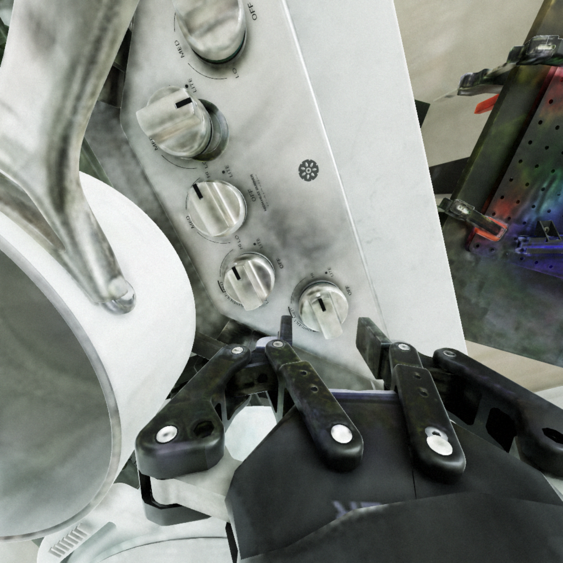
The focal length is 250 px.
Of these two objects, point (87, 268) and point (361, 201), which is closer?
point (87, 268)

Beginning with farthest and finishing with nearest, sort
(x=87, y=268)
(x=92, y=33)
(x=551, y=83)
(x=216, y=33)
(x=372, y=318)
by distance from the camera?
(x=551, y=83), (x=372, y=318), (x=216, y=33), (x=87, y=268), (x=92, y=33)

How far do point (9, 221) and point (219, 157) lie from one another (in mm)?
146

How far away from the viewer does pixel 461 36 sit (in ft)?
2.972

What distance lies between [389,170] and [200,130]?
151 millimetres

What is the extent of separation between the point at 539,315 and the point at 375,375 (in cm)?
51.3

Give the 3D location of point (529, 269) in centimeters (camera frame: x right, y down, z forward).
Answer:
(40.5, -2.0, 41.2)

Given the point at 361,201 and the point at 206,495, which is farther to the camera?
the point at 361,201

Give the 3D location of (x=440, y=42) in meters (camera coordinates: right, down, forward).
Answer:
(0.574, -0.867, 0.914)

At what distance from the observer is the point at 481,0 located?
0.873 m

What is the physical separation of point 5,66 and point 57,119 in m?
0.016

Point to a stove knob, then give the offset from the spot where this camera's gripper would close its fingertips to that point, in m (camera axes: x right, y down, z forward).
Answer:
(206,209), offset (-0.080, -0.081, 0.004)

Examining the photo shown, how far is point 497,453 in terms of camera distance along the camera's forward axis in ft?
0.232

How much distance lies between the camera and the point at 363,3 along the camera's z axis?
0.582ft

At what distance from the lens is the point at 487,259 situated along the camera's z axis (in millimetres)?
423

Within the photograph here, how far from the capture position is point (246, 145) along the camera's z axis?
7.82 inches

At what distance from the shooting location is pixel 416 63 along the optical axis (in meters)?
0.938

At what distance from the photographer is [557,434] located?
0.076m
